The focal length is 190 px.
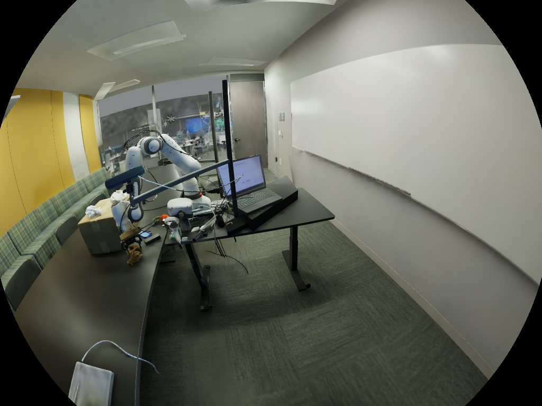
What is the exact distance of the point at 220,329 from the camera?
128.6 centimetres

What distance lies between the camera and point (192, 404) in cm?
67.7

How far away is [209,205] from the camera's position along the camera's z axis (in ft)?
4.418

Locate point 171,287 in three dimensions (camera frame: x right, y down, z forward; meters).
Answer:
(-1.022, 0.865, 1.673)

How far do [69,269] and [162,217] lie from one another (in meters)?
0.913

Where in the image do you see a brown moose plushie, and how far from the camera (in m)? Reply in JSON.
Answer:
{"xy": [132, 260], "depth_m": 0.938}

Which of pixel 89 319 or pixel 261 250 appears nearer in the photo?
pixel 89 319

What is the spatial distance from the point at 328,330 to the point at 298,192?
48.63 inches

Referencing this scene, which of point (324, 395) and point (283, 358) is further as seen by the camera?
point (283, 358)

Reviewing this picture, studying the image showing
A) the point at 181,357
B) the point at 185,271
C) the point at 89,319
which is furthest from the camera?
the point at 185,271

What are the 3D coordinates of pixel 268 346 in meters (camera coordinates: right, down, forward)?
(-0.021, 1.060, 1.156)

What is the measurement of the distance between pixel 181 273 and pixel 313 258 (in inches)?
58.18

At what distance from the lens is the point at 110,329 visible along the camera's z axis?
0.524 m

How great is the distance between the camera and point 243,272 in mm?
1923

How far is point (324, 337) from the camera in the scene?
1.197 meters

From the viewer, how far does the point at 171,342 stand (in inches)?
43.83

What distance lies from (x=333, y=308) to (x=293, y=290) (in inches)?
16.35

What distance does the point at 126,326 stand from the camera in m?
0.566
